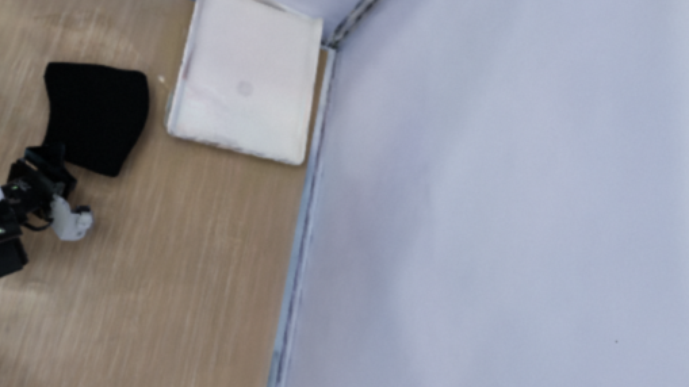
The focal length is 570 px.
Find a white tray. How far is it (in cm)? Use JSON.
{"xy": [232, 107], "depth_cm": 124.3}
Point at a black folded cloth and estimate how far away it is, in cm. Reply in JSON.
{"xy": [95, 129], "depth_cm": 106.3}
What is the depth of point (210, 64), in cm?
124.6
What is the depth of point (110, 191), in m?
1.086
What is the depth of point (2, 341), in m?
0.946
